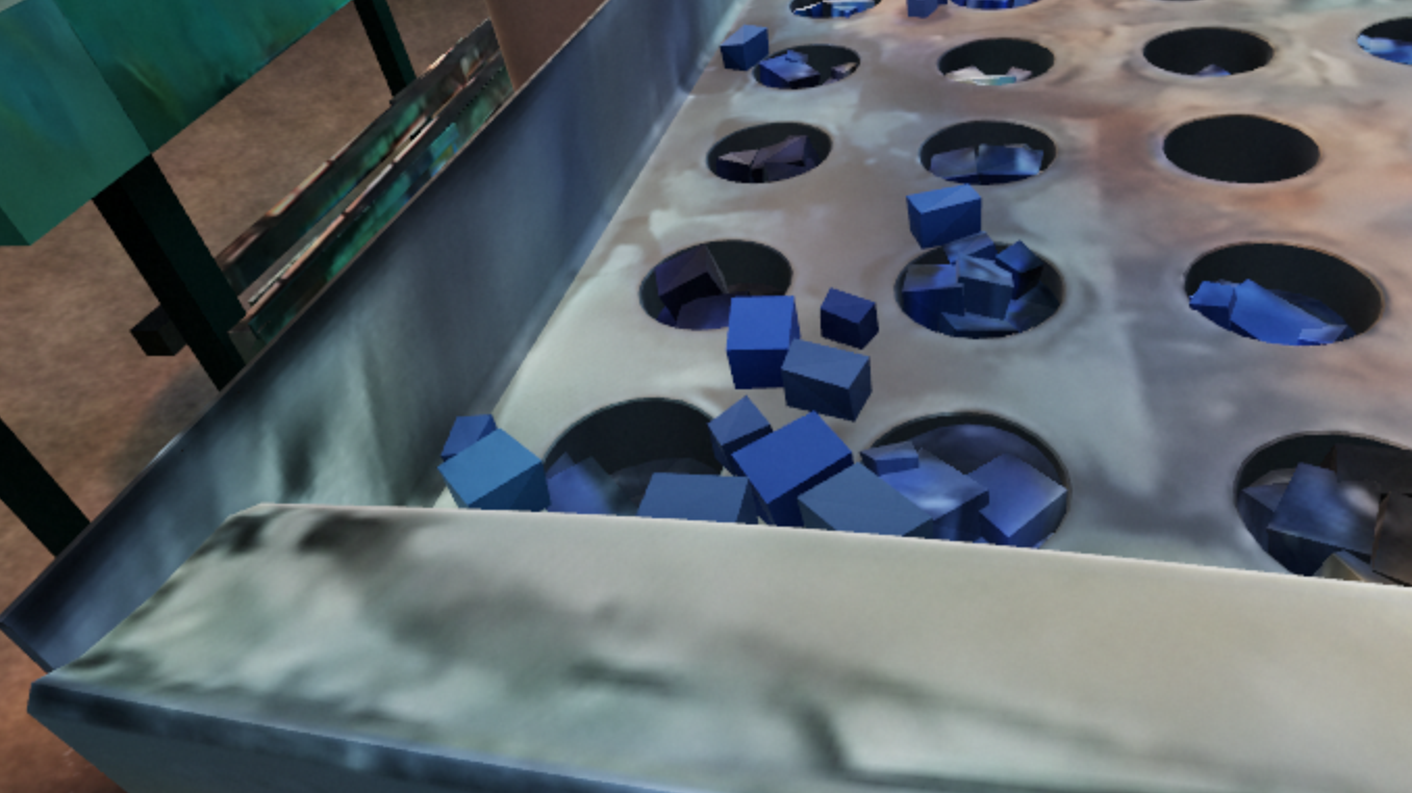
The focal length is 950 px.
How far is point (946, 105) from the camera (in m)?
0.262
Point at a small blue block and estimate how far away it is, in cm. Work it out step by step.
Pixel: (807, 375)
Edges: (781, 369), (872, 392)
Apparent span = sqrt((872 - 781)^2 + (392 - 369)^2) = 94 px
Physical span: about 1.8 cm
Depth = focal length * physical span / apparent span = 950 * 1.8 / 94 = 18.2 cm
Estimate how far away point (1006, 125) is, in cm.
25.1
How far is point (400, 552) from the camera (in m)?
0.115
